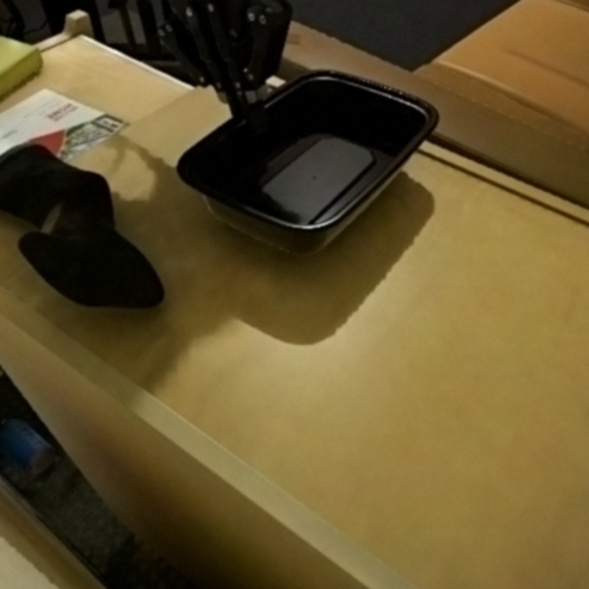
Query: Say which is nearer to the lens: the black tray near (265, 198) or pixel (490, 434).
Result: Pixel (490, 434)
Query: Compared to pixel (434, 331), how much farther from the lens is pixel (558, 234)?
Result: 76 millimetres
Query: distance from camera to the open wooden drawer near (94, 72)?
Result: 710 millimetres
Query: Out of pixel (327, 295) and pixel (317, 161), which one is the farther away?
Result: Pixel (317, 161)
